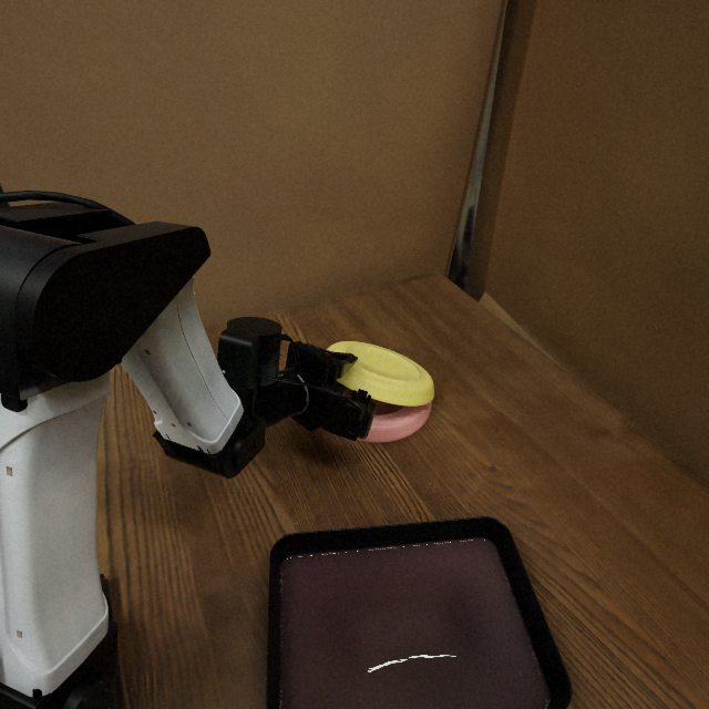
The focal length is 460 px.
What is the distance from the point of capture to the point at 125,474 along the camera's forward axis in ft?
1.97

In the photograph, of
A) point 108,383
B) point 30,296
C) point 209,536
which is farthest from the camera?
point 209,536

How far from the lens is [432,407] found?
722mm

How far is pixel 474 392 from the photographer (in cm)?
75.2

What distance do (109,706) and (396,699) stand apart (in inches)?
9.66

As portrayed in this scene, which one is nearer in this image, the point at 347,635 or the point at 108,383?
the point at 108,383

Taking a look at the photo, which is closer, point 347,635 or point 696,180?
point 347,635

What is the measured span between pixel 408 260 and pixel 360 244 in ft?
0.48

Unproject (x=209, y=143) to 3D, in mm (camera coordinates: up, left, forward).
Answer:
(308, 211, 672)

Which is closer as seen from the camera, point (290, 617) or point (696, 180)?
point (290, 617)

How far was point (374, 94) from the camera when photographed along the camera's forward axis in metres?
0.75

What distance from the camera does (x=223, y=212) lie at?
74.2 cm

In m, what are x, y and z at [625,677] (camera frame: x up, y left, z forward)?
(-0.317, -0.266, 0.452)

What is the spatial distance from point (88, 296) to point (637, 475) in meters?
0.70

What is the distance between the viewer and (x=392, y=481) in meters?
0.61

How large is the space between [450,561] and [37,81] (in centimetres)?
73.8

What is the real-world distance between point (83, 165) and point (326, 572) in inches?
23.69

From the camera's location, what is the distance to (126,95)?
0.59 metres

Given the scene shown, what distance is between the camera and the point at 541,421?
710 mm

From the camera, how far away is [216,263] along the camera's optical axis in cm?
78.9

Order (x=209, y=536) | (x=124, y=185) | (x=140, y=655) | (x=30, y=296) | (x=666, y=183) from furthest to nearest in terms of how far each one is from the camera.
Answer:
(x=124, y=185)
(x=666, y=183)
(x=209, y=536)
(x=140, y=655)
(x=30, y=296)

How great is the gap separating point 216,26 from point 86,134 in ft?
0.72

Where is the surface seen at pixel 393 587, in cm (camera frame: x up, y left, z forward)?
(-25.2, -4.3, 49.8)
